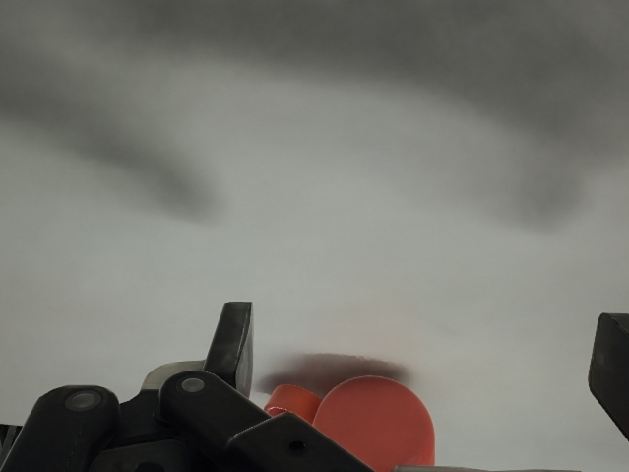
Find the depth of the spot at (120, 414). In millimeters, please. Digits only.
110
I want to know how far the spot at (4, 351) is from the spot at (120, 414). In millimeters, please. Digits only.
167
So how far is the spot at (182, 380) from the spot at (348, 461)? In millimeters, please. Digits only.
39
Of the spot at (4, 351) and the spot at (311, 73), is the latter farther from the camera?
Nope
